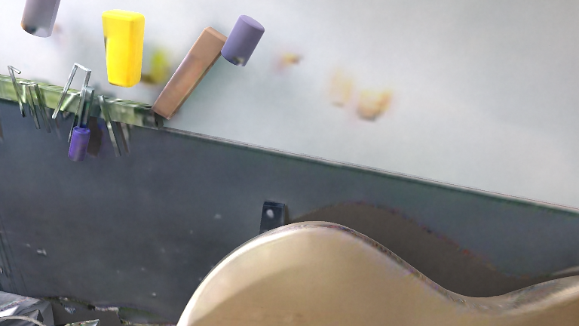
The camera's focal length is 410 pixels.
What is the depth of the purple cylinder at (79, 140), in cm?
42.2
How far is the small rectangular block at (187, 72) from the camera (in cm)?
34.9
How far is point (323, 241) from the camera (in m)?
0.349
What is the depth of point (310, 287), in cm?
34.5
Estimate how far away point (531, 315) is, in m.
0.358
